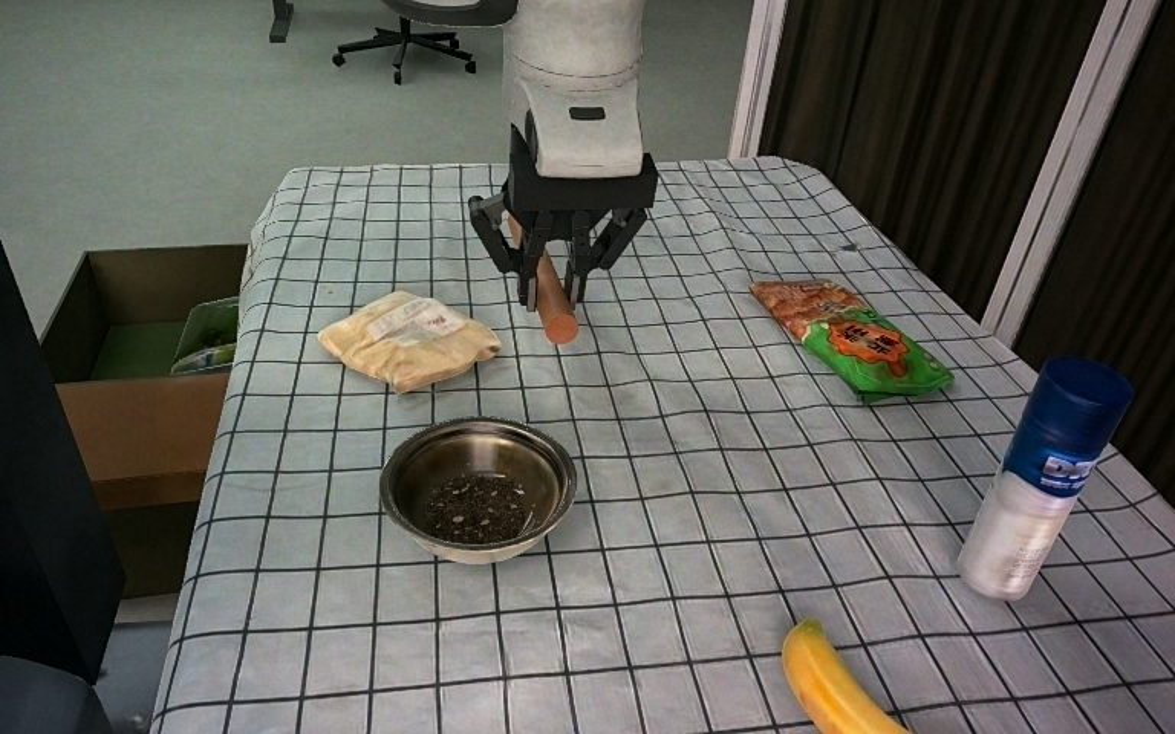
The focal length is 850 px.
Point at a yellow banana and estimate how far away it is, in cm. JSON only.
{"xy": [819, 698], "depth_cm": 47.4}
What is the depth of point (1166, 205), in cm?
71.0
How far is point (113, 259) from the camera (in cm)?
147.1
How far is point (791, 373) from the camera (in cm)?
77.5
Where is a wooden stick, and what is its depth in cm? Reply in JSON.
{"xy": [562, 331], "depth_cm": 64.1}
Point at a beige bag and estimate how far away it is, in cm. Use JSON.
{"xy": [424, 354], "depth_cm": 72.0}
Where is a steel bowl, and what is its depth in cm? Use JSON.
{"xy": [548, 482], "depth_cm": 60.6}
